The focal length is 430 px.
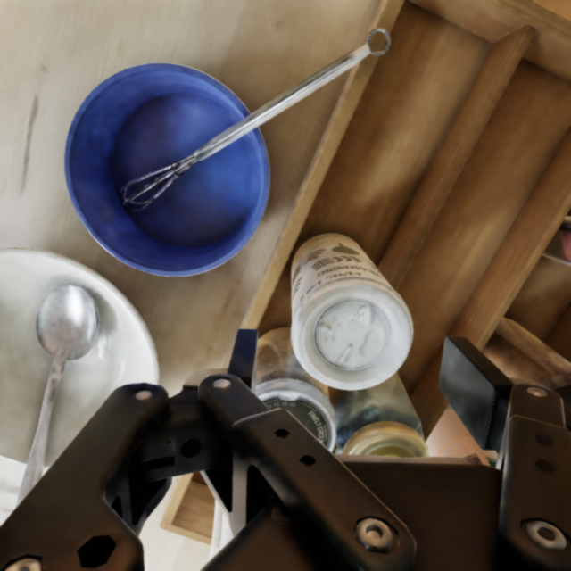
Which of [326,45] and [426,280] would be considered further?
[426,280]

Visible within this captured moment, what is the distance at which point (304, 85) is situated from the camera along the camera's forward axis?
0.193 metres

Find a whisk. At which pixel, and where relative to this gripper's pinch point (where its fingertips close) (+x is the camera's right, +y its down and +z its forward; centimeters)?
(297,91), offset (-1.8, -11.2, 3.0)

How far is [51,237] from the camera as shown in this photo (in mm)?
285

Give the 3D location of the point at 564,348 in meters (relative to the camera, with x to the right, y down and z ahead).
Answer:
(0.176, 0.040, 0.274)

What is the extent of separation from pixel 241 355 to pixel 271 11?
21.1 centimetres

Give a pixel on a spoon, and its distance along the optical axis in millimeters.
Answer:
(60, 319), 286 millimeters

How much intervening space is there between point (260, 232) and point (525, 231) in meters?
0.159

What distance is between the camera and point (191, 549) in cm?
36.1

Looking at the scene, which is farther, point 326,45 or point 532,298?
point 532,298

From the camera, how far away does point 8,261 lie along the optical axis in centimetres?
24.7

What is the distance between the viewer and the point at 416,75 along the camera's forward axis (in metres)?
0.246

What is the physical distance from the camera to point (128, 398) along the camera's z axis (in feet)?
0.336

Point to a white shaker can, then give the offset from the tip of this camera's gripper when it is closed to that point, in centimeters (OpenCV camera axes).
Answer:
(348,295), offset (0.2, -2.0, 0.6)

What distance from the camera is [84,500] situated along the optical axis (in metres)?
0.072

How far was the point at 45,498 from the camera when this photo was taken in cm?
7.2

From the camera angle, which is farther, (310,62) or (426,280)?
(426,280)

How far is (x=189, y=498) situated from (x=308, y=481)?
279 millimetres

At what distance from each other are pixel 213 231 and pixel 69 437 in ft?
0.547

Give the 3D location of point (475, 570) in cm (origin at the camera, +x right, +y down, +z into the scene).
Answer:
(2.9, 4.3, 6.5)
